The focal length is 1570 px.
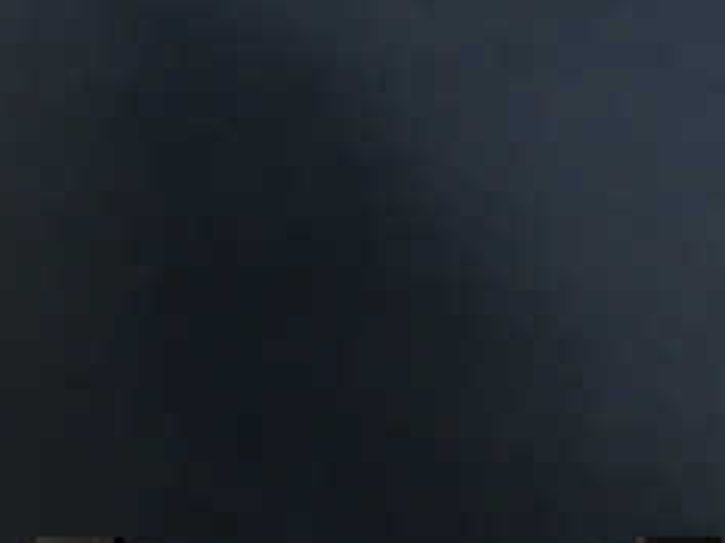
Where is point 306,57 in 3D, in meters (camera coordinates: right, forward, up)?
(-0.011, 0.316, 0.043)

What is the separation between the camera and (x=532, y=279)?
0.292m

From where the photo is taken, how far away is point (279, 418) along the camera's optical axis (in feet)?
0.904

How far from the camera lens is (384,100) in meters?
0.312

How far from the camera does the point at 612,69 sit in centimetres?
31.7

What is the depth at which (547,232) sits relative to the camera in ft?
0.974

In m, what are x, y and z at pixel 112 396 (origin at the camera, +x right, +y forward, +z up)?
(-0.044, 0.277, -0.022)

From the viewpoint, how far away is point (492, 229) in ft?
0.974

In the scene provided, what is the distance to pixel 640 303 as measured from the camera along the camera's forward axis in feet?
0.950

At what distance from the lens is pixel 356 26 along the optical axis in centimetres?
32.1

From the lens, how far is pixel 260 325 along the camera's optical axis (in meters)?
0.285

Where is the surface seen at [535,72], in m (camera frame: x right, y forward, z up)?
(0.035, 0.316, 0.040)
